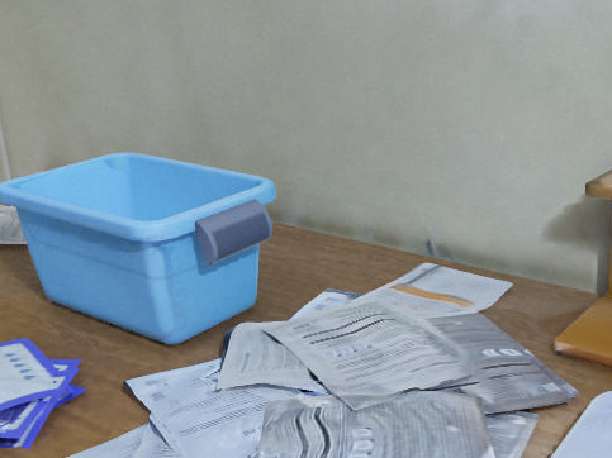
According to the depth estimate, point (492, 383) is 0.651 meters from the camera.
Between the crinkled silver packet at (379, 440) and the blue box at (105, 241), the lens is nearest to the crinkled silver packet.
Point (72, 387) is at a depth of 0.705 meters.
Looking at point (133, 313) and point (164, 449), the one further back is point (133, 313).
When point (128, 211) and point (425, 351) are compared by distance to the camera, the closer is point (425, 351).
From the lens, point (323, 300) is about 0.846 meters away.
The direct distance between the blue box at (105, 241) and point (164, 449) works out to 0.229 meters.
